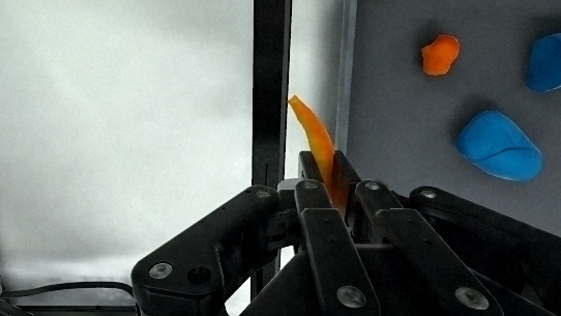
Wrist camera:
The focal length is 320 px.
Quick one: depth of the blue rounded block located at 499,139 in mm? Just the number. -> 197
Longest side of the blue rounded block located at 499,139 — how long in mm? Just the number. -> 52
